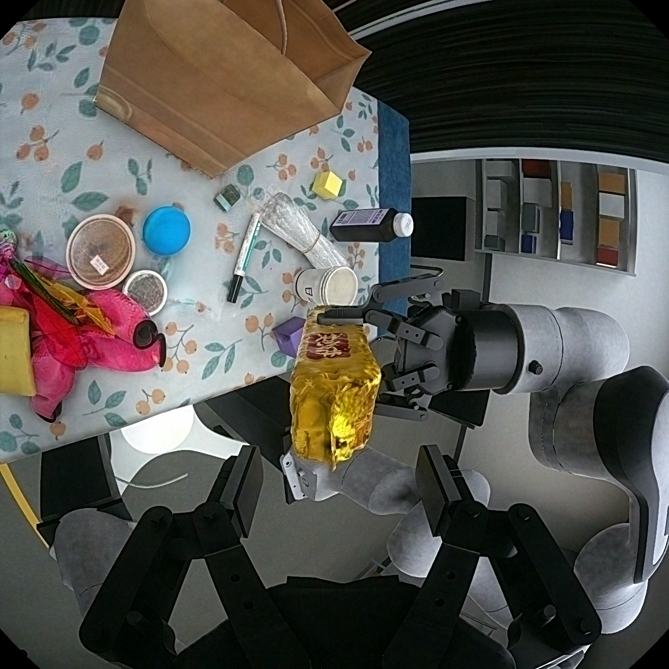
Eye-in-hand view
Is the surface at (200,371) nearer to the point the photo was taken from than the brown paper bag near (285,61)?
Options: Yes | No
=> No
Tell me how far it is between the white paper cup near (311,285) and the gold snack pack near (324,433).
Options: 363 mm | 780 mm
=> 363 mm
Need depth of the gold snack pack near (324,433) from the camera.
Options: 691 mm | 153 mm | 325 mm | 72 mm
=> 153 mm
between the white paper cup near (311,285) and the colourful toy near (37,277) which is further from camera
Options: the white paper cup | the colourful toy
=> the white paper cup
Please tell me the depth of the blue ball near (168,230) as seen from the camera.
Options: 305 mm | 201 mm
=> 305 mm
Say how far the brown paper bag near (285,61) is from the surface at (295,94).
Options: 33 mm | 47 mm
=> 33 mm
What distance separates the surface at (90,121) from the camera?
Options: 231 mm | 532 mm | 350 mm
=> 231 mm
